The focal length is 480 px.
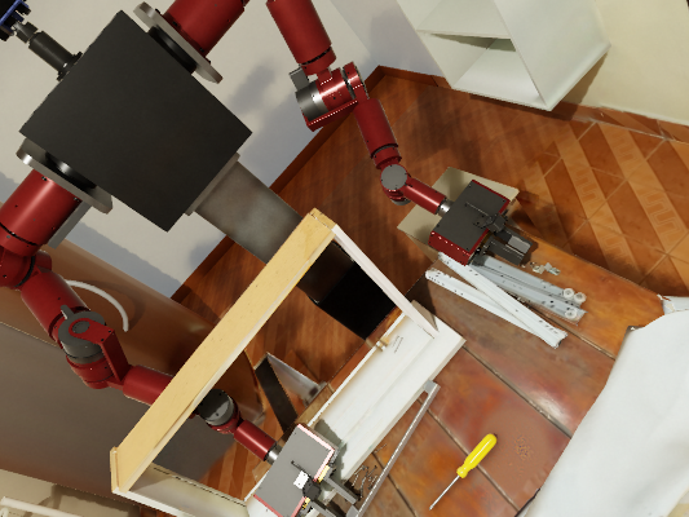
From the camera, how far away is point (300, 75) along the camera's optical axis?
1.042 meters

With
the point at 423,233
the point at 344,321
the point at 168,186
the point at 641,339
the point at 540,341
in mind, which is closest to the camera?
the point at 641,339

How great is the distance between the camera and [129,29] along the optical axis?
844mm

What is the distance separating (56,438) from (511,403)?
1928 mm

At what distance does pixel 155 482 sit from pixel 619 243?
1.611 metres

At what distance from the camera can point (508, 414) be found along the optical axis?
2.562 feet

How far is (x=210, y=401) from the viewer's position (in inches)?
33.00

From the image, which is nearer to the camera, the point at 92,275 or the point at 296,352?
the point at 92,275

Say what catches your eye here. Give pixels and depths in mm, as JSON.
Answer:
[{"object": "yellow handled screwdriver", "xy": [463, 469], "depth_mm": 761}, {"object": "white drawer slide", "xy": [475, 278], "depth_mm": 951}, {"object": "grey drawer slides", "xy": [544, 301], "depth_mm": 838}, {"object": "silver bar handle", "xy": [431, 388], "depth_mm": 883}]

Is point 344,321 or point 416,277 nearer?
point 344,321

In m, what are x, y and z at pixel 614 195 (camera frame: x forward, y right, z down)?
(1.803, 1.006, -0.234)

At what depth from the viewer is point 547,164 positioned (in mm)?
2094

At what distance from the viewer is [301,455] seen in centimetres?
86.6

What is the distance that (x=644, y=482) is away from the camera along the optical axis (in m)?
0.605

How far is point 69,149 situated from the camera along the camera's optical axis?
34.37 inches

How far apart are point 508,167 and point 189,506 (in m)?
1.937

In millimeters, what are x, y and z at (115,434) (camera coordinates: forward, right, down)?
(2048, -988, 762)

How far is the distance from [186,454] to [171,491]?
156.9cm
